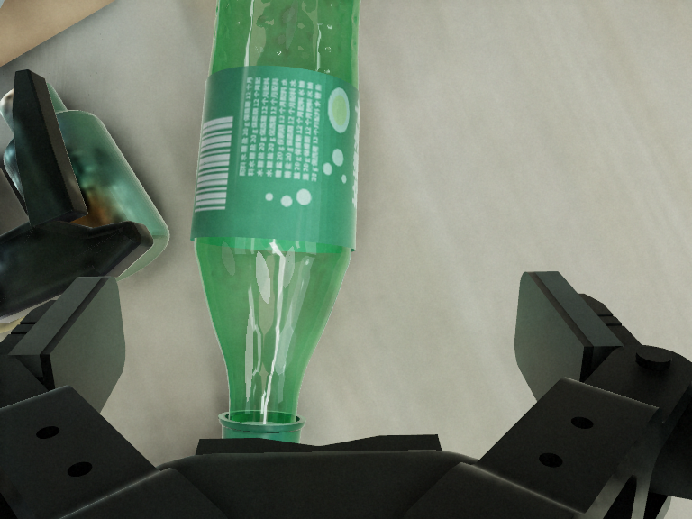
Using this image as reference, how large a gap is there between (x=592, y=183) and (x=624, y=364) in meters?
0.185

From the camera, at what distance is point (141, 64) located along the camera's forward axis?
0.310 meters

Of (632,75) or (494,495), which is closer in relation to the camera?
(494,495)

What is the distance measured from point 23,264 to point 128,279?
7.6 centimetres

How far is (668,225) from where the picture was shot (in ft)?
0.881

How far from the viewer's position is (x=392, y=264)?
0.285 meters

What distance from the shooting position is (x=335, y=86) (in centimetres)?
24.5

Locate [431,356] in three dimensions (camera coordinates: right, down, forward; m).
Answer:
(0.034, 0.039, 0.280)

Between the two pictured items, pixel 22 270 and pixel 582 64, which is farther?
pixel 582 64

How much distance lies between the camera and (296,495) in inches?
3.07

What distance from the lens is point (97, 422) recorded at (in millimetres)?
81

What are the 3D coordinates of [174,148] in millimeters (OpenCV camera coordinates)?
(-75, -49, 304)

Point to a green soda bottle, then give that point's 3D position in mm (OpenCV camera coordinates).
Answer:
[296,241], at (-17, -6, 235)

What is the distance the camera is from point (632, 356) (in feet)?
0.349

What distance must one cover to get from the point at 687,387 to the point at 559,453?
0.034 meters

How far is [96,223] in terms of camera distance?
0.860 ft

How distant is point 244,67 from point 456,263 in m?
0.113

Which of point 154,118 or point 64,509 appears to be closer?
point 64,509
